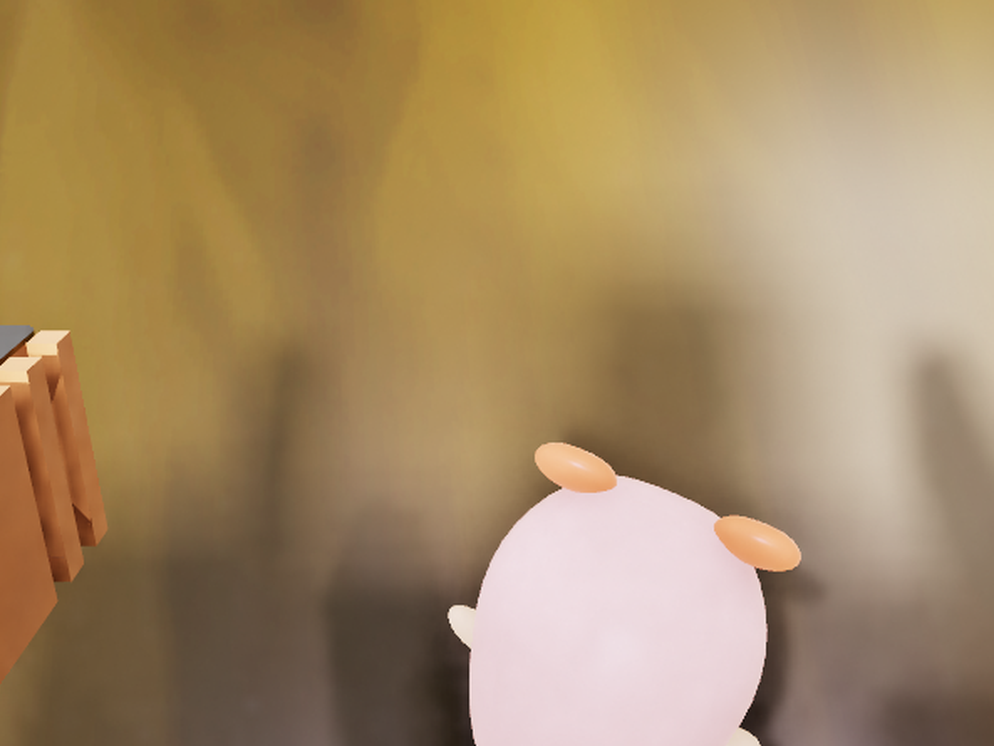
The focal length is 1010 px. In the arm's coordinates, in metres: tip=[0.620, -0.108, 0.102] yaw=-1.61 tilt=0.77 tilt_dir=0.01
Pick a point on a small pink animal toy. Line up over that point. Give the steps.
Small pink animal toy: at (634, 577)
Where the gripper would land: (585, 494)
Gap right in the picture ≈ 0.004 m
Gap up in the picture ≈ -0.009 m
Picture right, in the arm's axes = (cos(yaw), sin(yaw)) = (cos(-1.61), sin(-1.61)) = (-0.039, -0.999)
Picture up, in the arm's axes = (-sin(yaw), cos(yaw)) = (0.999, -0.039)
Move = gap right × picture right + gap up × picture up = 0.004 × (-0.039, -0.999) + (-0.009) × (0.999, -0.039) = (-0.009, -0.004) m
New position = tip + move = (0.620, -0.108) + (-0.009, -0.004) = (0.611, -0.112) m
Length of the move = √((-0.009)² + (-0.004)²) = 0.010 m
Lined up already (within 0.02 m)? 0.010 < 0.02, so yes
